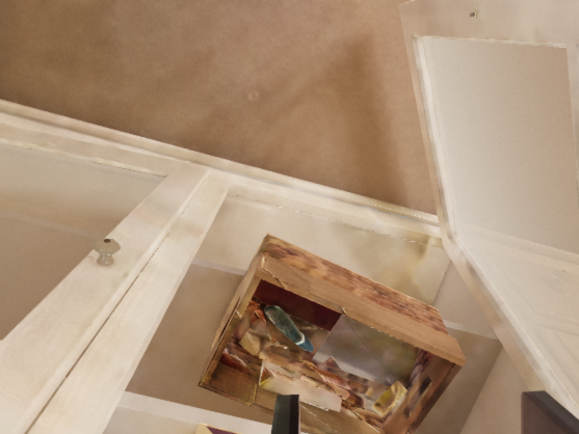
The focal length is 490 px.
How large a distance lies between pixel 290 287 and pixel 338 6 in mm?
626

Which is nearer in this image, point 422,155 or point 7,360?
point 7,360

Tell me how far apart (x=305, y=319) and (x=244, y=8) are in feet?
2.053

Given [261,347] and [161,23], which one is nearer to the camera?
[261,347]

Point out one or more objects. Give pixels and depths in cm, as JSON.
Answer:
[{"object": "open container", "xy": [370, 361], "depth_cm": 69.8}]

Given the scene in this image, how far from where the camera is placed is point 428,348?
0.615 metres

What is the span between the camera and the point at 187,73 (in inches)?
39.97

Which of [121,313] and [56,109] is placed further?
[56,109]

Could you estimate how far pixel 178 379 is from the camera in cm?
80.5

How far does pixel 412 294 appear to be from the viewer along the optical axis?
1.074m

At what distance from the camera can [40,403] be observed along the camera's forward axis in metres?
0.389

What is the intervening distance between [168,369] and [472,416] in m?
0.496

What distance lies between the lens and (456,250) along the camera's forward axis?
88.0cm

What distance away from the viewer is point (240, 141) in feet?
3.480

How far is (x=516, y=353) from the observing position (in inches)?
25.02

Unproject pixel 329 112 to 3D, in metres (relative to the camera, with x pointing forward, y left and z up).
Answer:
(1.031, -0.084, 0.221)

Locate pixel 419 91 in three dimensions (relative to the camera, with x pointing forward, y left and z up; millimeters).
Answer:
(860, -230, 221)

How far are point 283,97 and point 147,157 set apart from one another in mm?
304
